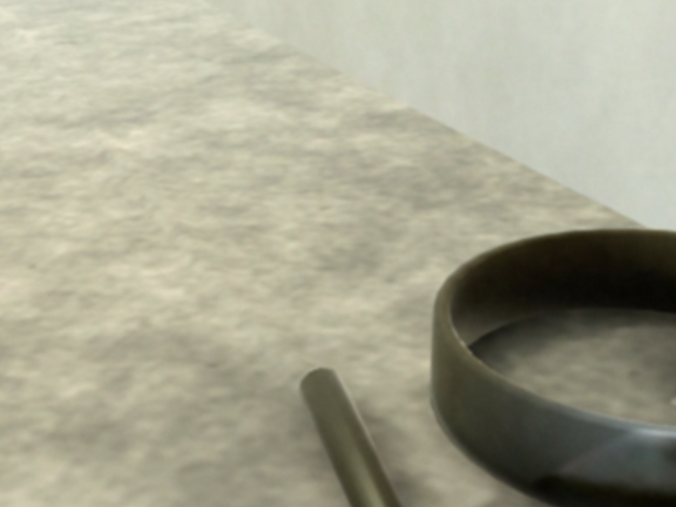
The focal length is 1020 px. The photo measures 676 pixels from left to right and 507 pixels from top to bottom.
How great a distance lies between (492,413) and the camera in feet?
0.88

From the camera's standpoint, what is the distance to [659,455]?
243 mm

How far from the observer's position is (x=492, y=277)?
13.37 inches

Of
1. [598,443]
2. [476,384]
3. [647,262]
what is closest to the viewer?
[598,443]

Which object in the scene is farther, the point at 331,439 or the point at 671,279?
the point at 671,279

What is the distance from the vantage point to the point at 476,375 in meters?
0.27

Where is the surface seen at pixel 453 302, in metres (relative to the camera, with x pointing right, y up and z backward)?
(0.035, -0.016, -0.316)

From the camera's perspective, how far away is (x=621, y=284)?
1.179 ft

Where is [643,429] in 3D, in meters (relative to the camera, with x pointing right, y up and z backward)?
(0.071, -0.042, -0.243)

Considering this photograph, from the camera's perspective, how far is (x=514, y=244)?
34.3cm

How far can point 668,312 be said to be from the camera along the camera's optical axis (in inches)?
14.17

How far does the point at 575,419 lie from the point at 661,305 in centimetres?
12.5

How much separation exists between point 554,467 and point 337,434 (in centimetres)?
5.7

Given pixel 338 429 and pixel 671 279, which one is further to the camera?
pixel 671 279

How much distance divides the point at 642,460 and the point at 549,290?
11.7cm

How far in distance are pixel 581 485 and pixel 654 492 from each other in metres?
0.02

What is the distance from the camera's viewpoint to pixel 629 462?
0.809ft
